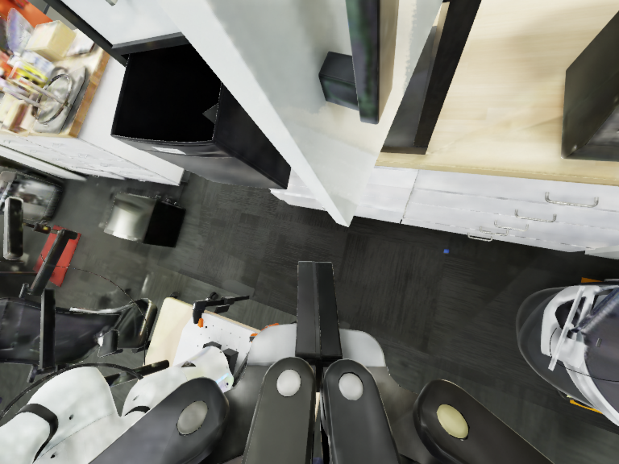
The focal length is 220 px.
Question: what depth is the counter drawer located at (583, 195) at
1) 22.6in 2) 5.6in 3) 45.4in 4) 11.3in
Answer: 1) 22.6in

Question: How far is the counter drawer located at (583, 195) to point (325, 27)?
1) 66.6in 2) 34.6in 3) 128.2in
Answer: 2) 34.6in

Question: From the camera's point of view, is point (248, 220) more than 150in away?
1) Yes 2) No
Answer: 2) No

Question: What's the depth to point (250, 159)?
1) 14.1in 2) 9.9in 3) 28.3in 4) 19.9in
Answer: 4) 19.9in

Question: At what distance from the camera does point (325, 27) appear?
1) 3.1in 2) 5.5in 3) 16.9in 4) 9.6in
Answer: 1) 3.1in

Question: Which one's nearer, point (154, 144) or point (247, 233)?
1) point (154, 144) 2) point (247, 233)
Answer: 1) point (154, 144)

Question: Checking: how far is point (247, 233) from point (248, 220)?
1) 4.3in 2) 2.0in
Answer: 1) 4.3in

